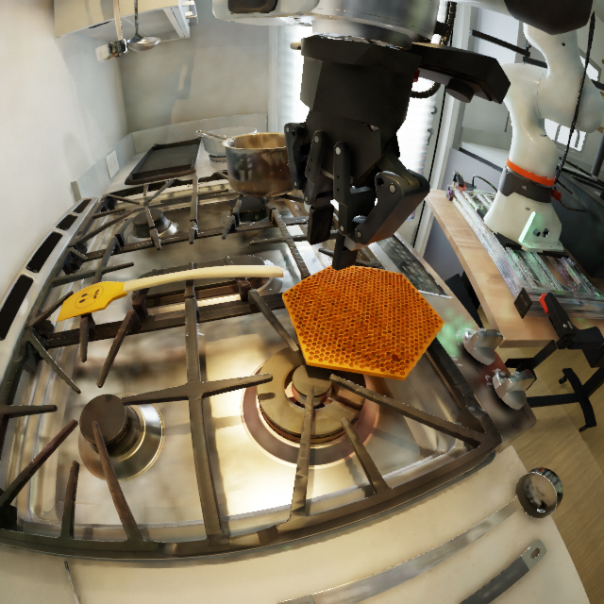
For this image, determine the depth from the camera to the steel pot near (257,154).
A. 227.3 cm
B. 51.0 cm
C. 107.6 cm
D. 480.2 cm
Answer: B
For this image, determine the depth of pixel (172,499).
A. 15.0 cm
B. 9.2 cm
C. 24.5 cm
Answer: C
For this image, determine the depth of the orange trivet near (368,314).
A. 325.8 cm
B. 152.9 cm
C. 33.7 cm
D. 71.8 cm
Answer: C
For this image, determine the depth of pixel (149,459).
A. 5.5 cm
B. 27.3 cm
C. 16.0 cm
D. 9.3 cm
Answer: B
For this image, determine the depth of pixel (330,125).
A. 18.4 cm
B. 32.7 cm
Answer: A
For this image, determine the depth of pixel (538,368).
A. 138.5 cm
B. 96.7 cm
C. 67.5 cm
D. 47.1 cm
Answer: A
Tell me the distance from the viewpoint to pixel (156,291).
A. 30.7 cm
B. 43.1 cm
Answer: B
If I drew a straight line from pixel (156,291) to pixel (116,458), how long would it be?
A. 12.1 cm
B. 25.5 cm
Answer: B
